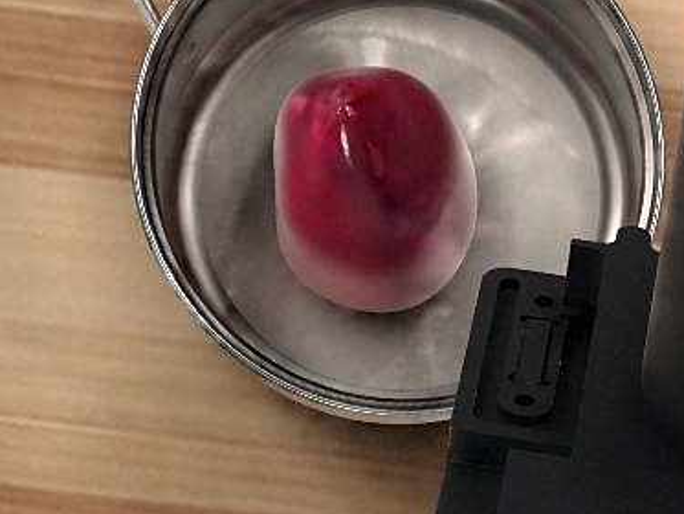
what's the real distance the point at column 164, row 147 to the red rounded cone at column 406, row 177
No need to be exact. Say it as you would aloud.
Answer:
six centimetres
What distance separates the point at column 556, row 133 from the point at column 241, row 305? No need to be exact. Say it as you would aloud.
Answer:
seven centimetres
Estimate the camera's range to the point at column 110, row 79. No need to be exact. Say it as you would aloud.
Answer:
seventy-eight centimetres
